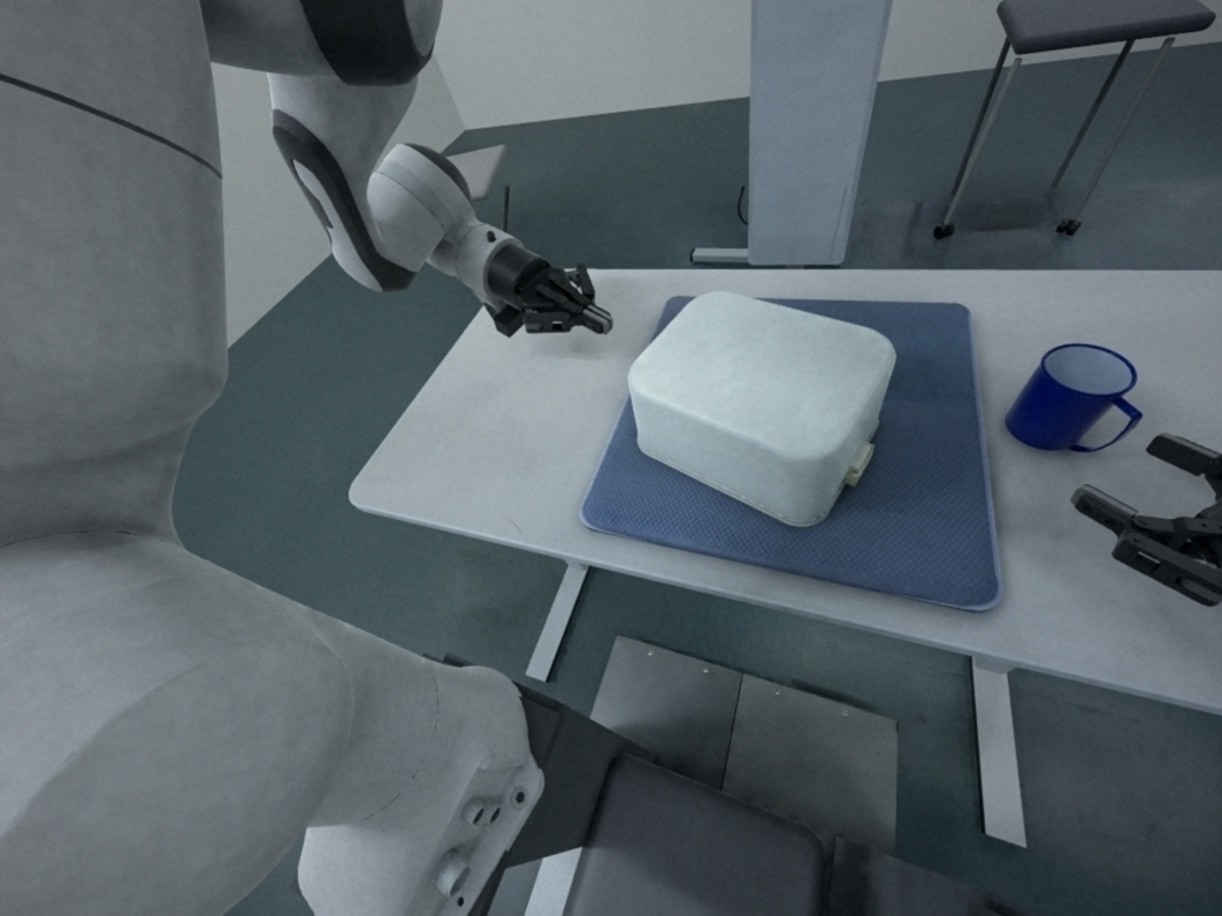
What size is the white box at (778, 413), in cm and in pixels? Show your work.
True size ≈ 26.9 cm
Edge pixels: (628, 375), (872, 437)
Apparent size = √((872 - 628)² + (437 - 375)²) = 252 px
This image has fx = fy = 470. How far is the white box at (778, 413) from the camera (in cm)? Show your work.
Distance = focal length · true size / apparent size = 470 · 26.9 / 252 = 50.2 cm
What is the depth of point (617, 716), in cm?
106.8
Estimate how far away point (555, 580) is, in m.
1.369
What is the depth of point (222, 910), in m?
0.138
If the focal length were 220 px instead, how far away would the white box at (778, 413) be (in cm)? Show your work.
Distance = focal length · true size / apparent size = 220 · 26.9 / 252 = 23.5 cm
